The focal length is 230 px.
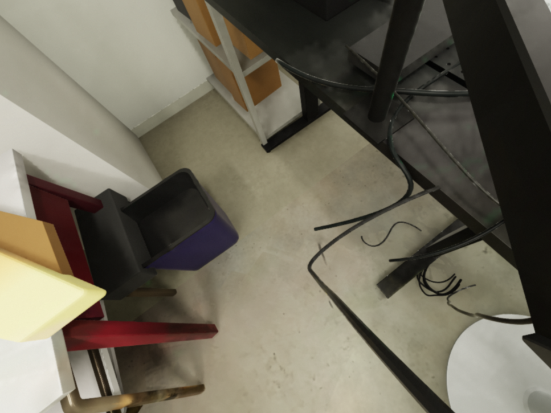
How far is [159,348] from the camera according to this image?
110.7cm

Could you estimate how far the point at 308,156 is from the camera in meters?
1.356

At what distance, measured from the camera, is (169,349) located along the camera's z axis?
109.8 cm

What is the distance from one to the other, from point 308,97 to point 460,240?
36.65 inches

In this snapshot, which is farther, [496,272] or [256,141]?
[256,141]

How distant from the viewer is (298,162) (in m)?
1.354

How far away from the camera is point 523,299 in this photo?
92.8 centimetres

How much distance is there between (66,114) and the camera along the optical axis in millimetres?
882

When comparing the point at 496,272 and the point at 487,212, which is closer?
the point at 487,212

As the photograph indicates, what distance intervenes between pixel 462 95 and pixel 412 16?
0.583ft

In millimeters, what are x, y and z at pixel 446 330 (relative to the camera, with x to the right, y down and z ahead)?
(694, 502, 935)

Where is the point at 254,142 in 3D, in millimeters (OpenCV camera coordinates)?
(-128, -409, 1466)

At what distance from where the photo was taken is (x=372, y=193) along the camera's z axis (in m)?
1.204

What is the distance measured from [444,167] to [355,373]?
0.960 meters

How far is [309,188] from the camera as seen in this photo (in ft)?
4.195

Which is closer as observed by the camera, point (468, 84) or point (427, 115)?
point (468, 84)

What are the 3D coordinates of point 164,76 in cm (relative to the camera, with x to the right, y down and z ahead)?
(-69.5, -82.5, 147.0)

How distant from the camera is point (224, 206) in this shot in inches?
52.43

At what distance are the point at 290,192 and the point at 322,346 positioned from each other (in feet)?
2.454

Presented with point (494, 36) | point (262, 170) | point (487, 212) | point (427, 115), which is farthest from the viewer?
point (262, 170)

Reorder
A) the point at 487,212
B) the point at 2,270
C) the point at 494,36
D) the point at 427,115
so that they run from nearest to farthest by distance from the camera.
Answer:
the point at 494,36 < the point at 487,212 < the point at 427,115 < the point at 2,270

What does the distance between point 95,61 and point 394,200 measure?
171.2cm

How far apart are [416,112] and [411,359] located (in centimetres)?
99.6
